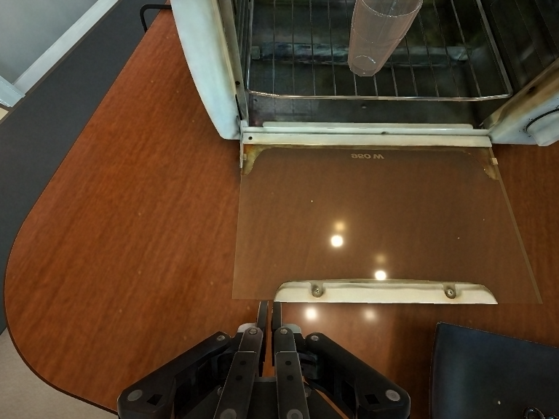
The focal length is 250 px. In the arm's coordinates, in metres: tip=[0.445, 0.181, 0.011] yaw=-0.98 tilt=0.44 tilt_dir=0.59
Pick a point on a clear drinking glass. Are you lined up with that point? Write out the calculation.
Clear drinking glass: at (394, 17)
Going straight down, the gripper lands at: (272, 307)
Offset right in the image ~ 0.094 m
Offset up in the image ~ 0.214 m
Image right, in the arm's axes = (cos(yaw), sin(yaw)) = (cos(-0.98), sin(-0.98)) = (0.557, -0.830)
Image up, in the arm's axes = (-sin(yaw), cos(yaw)) = (0.830, 0.557)
Move = offset right * image right + offset up * image up = 0.094 * (0.557, -0.830) + 0.214 * (0.830, 0.557) = (0.230, 0.041) m
Target = tip + move = (0.445, 0.181) + (0.230, 0.041) = (0.675, 0.222) m
Length of the move = sqrt(0.230**2 + 0.041**2) = 0.234 m
Lined up (within 0.02 m)? 0.234 >= 0.02, so no
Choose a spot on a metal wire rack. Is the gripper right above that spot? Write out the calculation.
Metal wire rack: at (509, 87)
Going straight down, the gripper lands at: (272, 307)
Offset right in the image ~ 0.229 m
Offset up in the image ~ 0.203 m
Image right, in the arm's axes = (cos(yaw), sin(yaw)) = (cos(-0.98), sin(-0.98)) = (0.557, -0.830)
Image up, in the arm's axes = (-sin(yaw), cos(yaw)) = (0.830, 0.557)
Move = offset right * image right + offset up * image up = 0.229 * (0.557, -0.830) + 0.203 * (0.830, 0.557) = (0.296, -0.077) m
Target = tip + move = (0.445, 0.181) + (0.296, -0.077) = (0.741, 0.104) m
Length of the move = sqrt(0.296**2 + (-0.077)**2) = 0.306 m
Lined up (within 0.02 m)? 0.306 >= 0.02, so no
